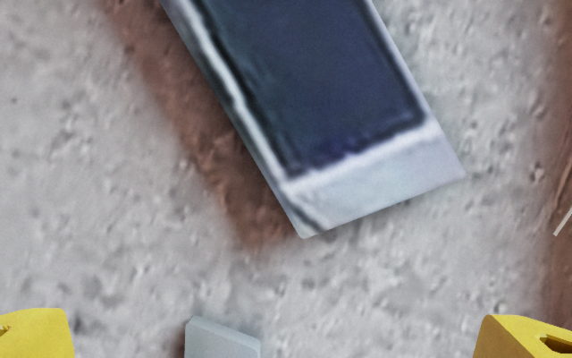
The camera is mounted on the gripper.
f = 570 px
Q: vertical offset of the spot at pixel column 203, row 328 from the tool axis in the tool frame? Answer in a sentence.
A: The up/down move of the end effector in its own frame that lines it up with the spot at pixel column 203, row 328 is 4.7 centimeters down.
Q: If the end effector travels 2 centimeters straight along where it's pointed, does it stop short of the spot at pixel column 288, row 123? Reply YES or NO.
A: YES
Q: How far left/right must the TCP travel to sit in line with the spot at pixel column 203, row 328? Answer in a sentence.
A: The sideways correction needed to align the end effector with the spot at pixel column 203, row 328 is 2.0 centimeters left.
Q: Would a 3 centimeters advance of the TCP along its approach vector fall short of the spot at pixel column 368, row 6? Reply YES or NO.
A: YES
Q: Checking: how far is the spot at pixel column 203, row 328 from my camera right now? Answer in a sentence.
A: From the viewpoint of this photo, the spot at pixel column 203, row 328 is 15.8 centimeters away.
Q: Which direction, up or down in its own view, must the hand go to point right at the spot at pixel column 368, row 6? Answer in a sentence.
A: Judging by the wrist camera, the tool tip reaches alignment with the spot at pixel column 368, row 6 by moving up.
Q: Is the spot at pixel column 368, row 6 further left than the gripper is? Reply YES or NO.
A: NO
